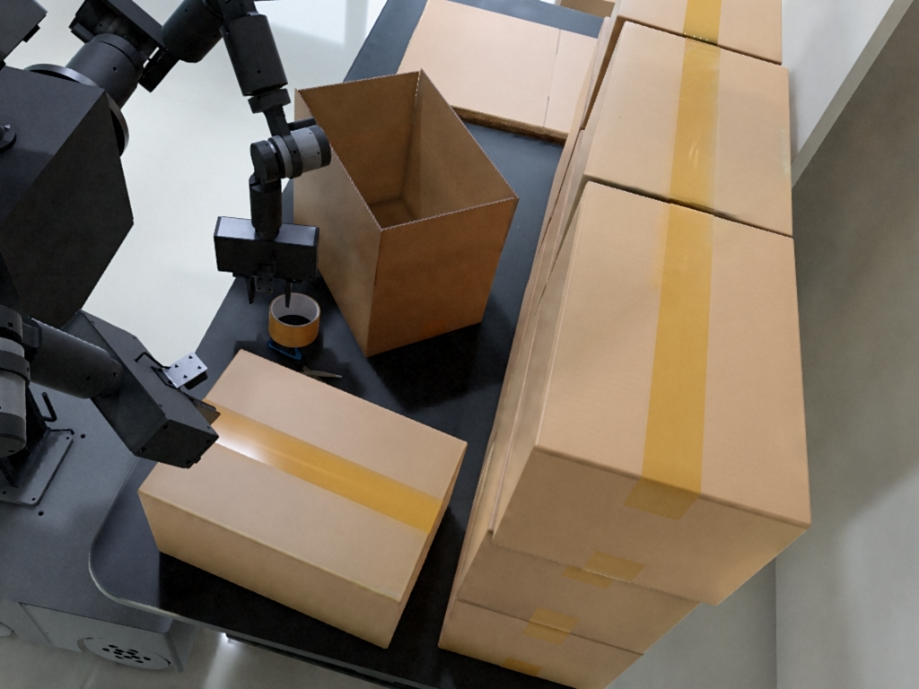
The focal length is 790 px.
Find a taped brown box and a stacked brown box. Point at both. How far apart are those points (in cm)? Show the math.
Taped brown box: pixel (360, 484), depth ≈ 105.2 cm
Stacked brown box: pixel (709, 115), depth ≈ 100.4 cm
Gap across the image ≈ 65.3 cm
Depth gap = 105.2 - 100.4 = 4.8 cm
Total distance = √(gap across the image² + depth gap²) = √(65.3² + 4.8²) = 65.5 cm
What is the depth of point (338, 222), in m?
1.333
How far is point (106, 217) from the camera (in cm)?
114.8
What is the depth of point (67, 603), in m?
1.516
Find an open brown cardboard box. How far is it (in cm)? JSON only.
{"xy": [390, 230], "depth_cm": 118.6}
